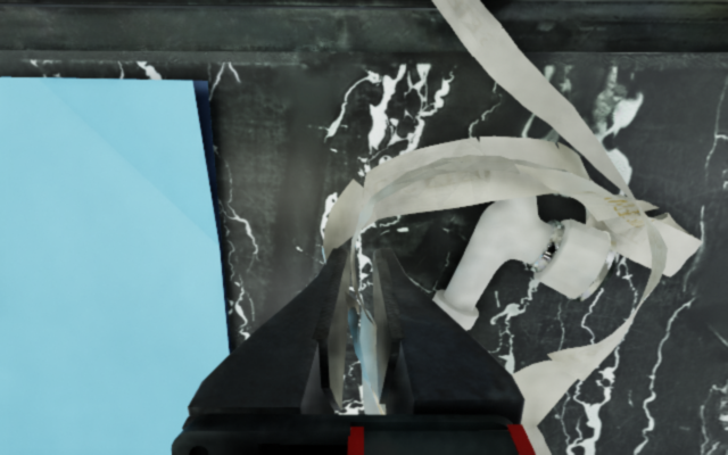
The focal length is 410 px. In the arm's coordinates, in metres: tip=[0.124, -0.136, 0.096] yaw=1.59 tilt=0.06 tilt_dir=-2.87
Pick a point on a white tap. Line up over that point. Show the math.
White tap: pixel (564, 254)
Spot straight below the gripper: (365, 218)
Offset right in the picture ≈ 0.100 m
Offset up in the picture ≈ -0.007 m
Picture right, in the arm's axes = (cos(yaw), sin(yaw)) = (cos(1.59), sin(1.59)) = (-0.019, 1.000)
Picture up, in the arm's axes = (-sin(yaw), cos(yaw)) = (-1.000, -0.019)
Move = offset right · picture right + offset up · picture up = 0.100 · (-0.019, 1.000) + (-0.007) · (-1.000, -0.019) = (0.005, 0.100) m
Goal = tip + move = (0.124, -0.136) + (0.005, 0.100) = (0.129, -0.036) m
Distance to move = √(0.005² + 0.100²) = 0.100 m
Lined up before moving (within 0.02 m)? 0.100 ≥ 0.02, so no
